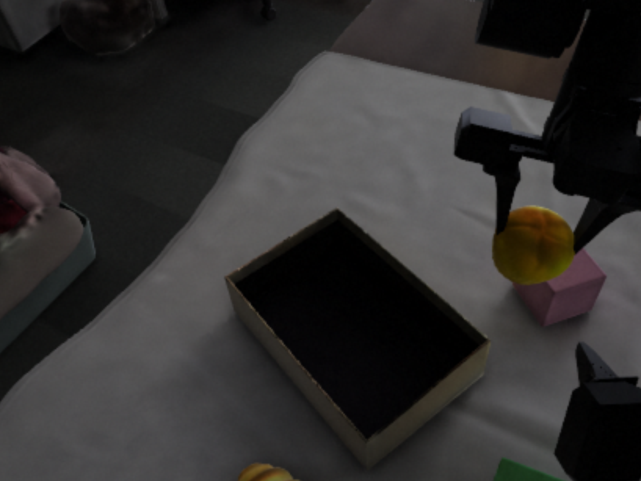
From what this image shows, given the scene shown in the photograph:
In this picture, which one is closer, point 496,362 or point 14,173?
point 496,362

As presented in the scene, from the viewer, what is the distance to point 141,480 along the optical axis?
587 mm

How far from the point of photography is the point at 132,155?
2097 millimetres

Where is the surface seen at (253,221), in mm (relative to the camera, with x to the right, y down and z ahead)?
(-89, -25, 801)

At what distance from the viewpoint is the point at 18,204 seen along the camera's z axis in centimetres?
165.0

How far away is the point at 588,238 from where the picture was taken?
1.723 ft

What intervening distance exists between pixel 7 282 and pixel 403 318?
118.1 cm

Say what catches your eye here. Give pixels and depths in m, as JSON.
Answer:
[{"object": "pale pink cloth", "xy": [8, 174], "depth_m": 1.744}, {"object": "open rectangular box", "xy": [339, 348], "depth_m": 0.664}]

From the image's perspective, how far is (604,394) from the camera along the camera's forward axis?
35.5 cm

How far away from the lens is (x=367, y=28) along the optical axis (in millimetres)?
1092

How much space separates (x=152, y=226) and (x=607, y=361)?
1.482 meters

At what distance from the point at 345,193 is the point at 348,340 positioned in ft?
0.758

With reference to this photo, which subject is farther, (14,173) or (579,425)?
(14,173)

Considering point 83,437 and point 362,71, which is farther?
point 362,71

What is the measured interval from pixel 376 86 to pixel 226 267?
0.408 m

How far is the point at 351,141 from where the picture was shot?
35.09 inches

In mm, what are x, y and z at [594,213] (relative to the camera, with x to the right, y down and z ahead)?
(227, -22, 516)

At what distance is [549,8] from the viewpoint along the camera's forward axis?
428 millimetres
